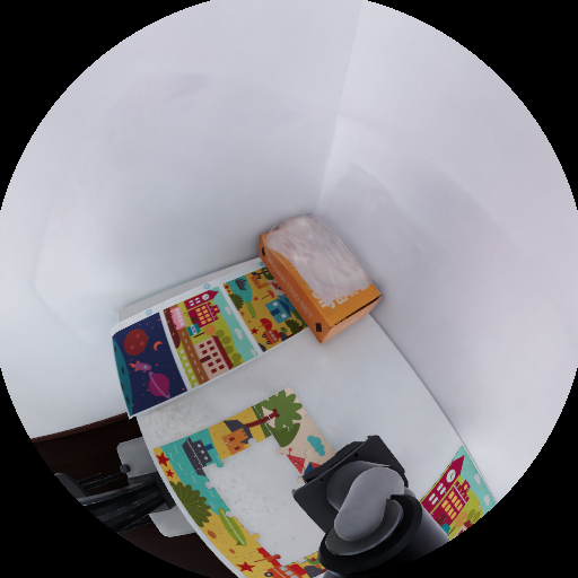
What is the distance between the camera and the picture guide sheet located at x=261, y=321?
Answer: 0.342 metres
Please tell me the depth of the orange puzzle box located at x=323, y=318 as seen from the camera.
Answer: 0.290 metres
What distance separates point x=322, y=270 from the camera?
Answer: 0.334 metres
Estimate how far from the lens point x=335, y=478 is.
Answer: 0.121 metres
